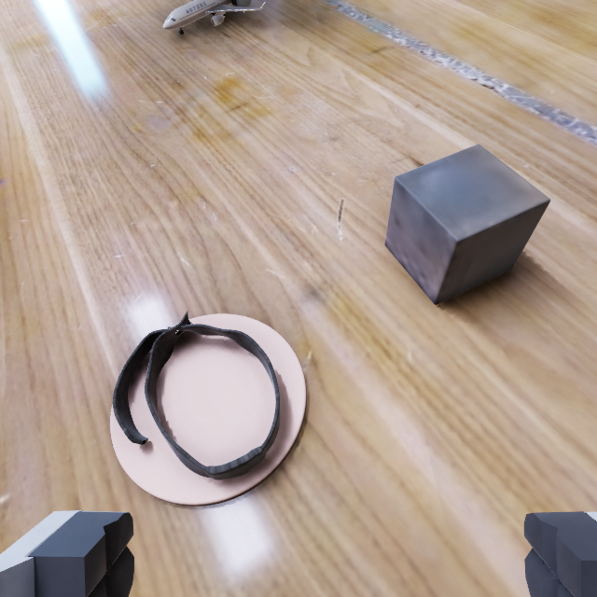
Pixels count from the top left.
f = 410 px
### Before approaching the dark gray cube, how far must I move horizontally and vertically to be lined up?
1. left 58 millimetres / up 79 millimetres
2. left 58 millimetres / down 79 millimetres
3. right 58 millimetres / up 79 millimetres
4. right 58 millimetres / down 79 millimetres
3.

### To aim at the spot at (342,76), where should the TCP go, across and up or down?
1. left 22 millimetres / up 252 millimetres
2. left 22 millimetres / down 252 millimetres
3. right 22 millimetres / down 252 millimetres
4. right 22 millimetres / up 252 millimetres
4.

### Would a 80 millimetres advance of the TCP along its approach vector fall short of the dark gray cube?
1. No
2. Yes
2.

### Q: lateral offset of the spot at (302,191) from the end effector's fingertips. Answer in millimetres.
Left 12 millimetres

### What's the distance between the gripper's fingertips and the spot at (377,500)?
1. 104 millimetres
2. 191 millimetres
1.

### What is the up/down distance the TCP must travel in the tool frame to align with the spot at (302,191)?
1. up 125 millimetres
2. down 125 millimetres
1.

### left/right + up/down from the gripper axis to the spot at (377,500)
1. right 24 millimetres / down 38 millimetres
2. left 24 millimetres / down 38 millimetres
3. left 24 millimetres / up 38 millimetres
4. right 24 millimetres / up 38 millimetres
1.

